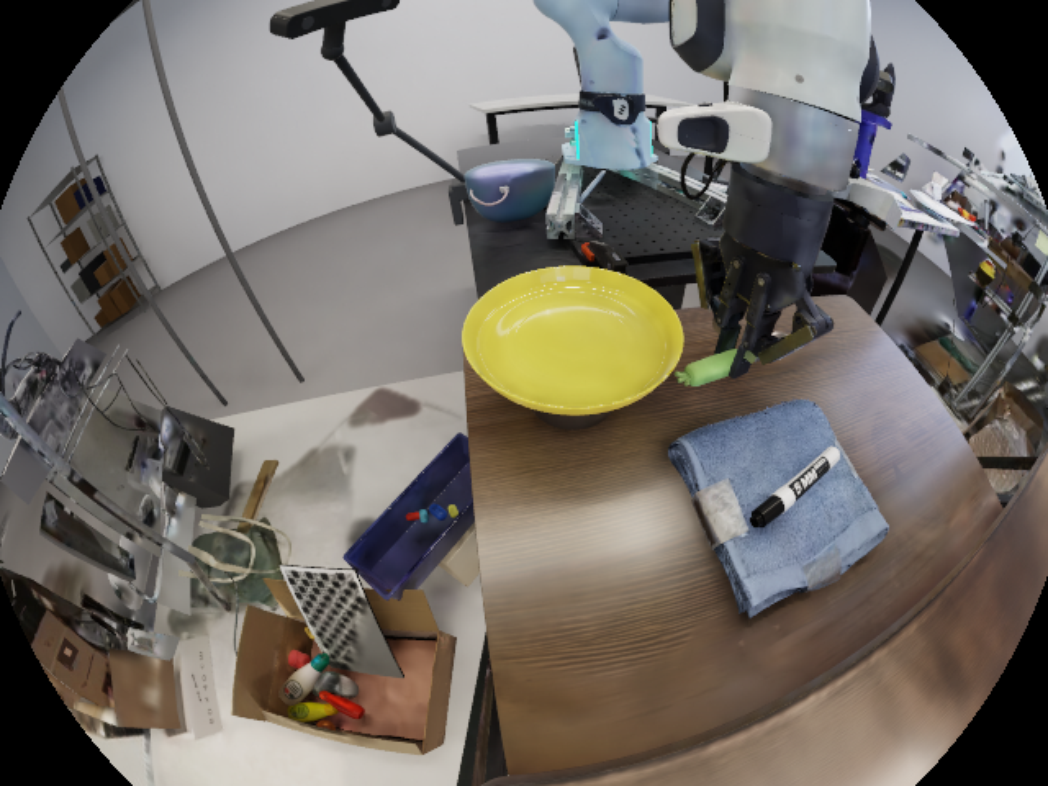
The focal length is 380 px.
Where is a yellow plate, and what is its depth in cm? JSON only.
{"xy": [596, 344], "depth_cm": 31.3}
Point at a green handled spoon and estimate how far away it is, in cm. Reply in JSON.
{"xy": [718, 365], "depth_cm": 29.5}
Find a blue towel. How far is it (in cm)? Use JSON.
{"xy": [755, 462], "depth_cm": 27.4}
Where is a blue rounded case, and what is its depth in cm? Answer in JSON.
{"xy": [519, 182], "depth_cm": 52.6}
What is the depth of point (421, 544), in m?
0.755
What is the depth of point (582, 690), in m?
0.201
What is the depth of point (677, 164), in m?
0.832
